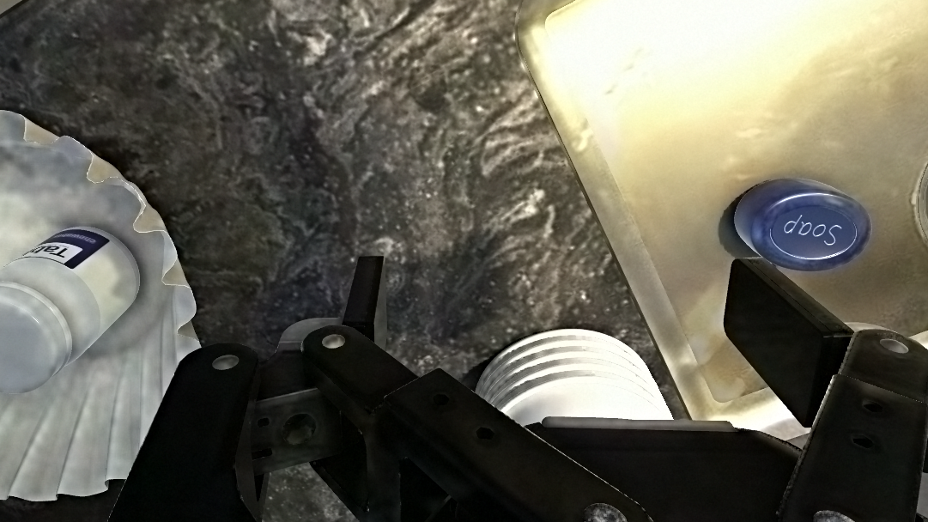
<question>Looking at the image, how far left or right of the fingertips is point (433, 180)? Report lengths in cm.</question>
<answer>2.9 centimetres left, more or less.</answer>
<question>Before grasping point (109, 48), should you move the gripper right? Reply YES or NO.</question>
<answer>NO</answer>
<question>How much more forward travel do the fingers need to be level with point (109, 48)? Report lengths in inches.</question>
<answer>4.3 inches.</answer>
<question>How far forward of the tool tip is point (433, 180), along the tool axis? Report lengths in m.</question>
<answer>0.103 metres along the approach axis.</answer>
